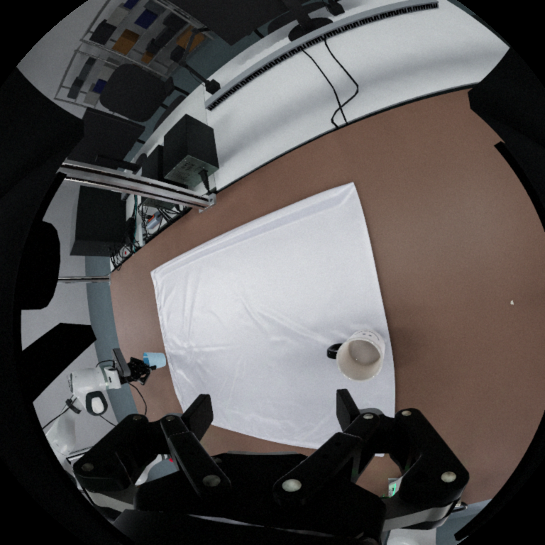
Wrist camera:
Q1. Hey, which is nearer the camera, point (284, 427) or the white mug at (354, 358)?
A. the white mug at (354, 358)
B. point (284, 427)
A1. A.

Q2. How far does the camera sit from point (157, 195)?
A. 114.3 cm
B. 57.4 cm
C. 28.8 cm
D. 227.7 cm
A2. B.

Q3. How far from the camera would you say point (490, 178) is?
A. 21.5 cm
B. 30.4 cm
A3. B.

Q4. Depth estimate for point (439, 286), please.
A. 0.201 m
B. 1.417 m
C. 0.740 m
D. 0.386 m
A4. D.

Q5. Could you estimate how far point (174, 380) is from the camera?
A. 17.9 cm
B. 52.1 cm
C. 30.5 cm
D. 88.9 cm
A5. D.

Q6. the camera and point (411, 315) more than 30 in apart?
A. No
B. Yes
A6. A.

